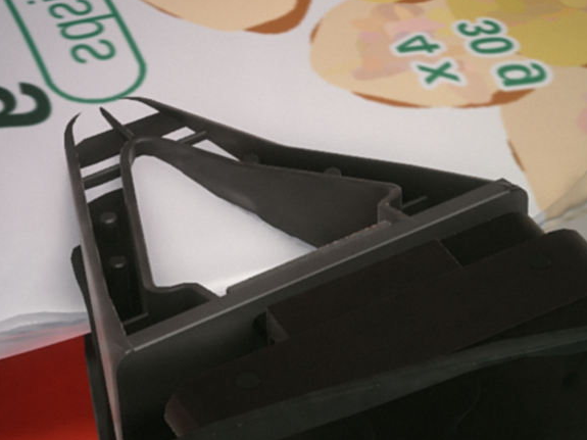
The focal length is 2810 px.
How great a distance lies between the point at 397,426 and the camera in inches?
14.48

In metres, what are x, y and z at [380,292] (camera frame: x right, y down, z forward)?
(0.012, 0.010, 0.374)

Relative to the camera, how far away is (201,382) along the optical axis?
0.362 m

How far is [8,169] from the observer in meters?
0.436

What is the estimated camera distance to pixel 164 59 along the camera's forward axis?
0.457 meters

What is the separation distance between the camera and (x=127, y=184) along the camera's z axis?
0.428 m

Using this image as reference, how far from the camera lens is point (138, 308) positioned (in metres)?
0.415

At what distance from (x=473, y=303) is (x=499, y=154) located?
0.076 m

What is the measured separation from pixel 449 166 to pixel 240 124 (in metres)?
0.034

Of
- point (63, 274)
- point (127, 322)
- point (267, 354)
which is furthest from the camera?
point (63, 274)

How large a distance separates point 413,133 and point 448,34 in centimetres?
2.6

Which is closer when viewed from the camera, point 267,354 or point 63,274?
point 267,354

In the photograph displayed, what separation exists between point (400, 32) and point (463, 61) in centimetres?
1.3

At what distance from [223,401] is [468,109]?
10.6 cm

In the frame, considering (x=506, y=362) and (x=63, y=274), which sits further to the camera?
(x=63, y=274)

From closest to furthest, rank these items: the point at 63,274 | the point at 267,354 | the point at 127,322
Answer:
the point at 267,354, the point at 127,322, the point at 63,274

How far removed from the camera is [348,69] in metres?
0.455

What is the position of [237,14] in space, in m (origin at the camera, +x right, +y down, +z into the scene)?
(-0.009, -0.034, 0.466)

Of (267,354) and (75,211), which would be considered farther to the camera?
(75,211)

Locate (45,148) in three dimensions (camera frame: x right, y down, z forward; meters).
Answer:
(-0.039, -0.011, 0.440)

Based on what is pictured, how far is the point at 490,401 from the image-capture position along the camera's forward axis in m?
0.375

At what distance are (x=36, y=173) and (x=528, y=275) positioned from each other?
0.312 ft

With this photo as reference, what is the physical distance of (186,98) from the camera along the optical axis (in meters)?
0.450
